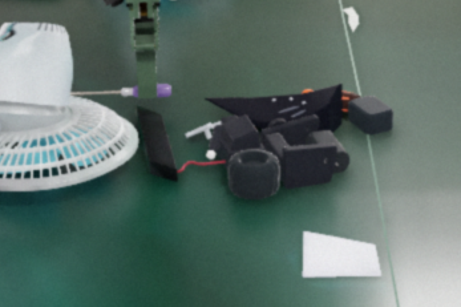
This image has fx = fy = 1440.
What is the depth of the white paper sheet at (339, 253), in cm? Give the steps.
Real size: about 7.5 cm
Opposite edges: (303, 253), (377, 253)
Size in pixels = 377 - 303 = 74 px
Distance from the camera = focal length * real size / size in pixels = 1440 * 7.5 / 74 = 145.9 cm
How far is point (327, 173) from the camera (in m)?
1.60
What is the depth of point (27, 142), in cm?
162.3
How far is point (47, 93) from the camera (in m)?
1.58
